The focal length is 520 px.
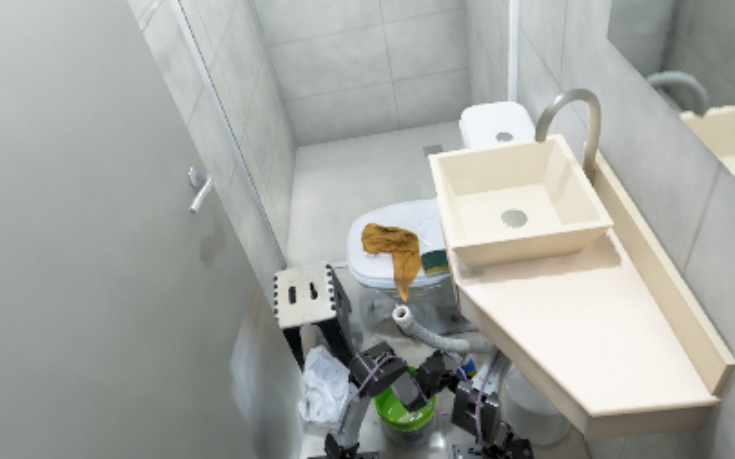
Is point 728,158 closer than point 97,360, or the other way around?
point 728,158

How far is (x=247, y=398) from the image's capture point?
4.606 ft

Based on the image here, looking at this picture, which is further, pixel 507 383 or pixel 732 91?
pixel 507 383

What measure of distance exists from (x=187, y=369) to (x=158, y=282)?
0.723 feet

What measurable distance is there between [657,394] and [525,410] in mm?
766

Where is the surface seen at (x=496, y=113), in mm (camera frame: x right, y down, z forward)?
(396, -365, 1602)

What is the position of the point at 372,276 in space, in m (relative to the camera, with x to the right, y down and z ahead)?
(0.013, 0.148, 1.700)

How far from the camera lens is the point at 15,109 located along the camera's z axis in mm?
676

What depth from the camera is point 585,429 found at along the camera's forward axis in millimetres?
922

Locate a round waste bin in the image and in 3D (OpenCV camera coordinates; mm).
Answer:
(518, 418), at (445, 558, 1636)

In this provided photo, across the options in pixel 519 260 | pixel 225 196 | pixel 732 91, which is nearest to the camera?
pixel 732 91

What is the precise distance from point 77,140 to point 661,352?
1.010 meters

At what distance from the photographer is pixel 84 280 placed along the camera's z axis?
809mm

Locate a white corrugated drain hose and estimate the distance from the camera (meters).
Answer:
(460, 347), 1.478 meters

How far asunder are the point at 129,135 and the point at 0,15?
301 millimetres

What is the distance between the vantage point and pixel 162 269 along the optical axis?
3.353 feet

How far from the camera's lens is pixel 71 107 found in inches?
30.69

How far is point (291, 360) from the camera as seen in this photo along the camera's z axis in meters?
1.746

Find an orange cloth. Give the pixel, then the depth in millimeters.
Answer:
[396,245], 1732 millimeters

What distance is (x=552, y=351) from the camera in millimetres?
927
